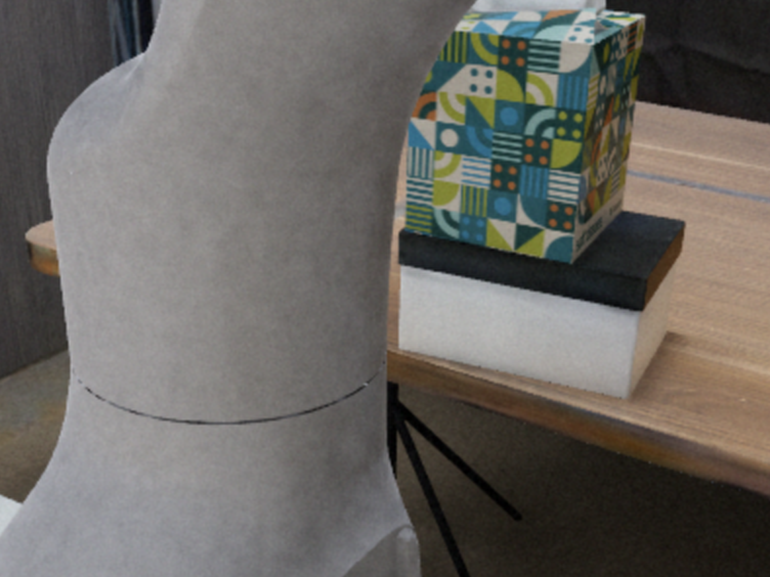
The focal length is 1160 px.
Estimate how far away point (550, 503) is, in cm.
218.6
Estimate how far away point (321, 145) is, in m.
0.33
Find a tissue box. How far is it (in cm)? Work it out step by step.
Location: (528, 126)
Edge pixels: (505, 250), (535, 11)
Size in pixels = sqrt((535 - 505)^2 + (250 - 11)^2) = 241 px
Actual size: about 13.8 cm
Depth = focal length * actual size / size in pixels = 1160 * 13.8 / 241 = 66.4 cm
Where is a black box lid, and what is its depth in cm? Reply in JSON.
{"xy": [622, 255], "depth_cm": 71.5}
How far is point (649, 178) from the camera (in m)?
1.12
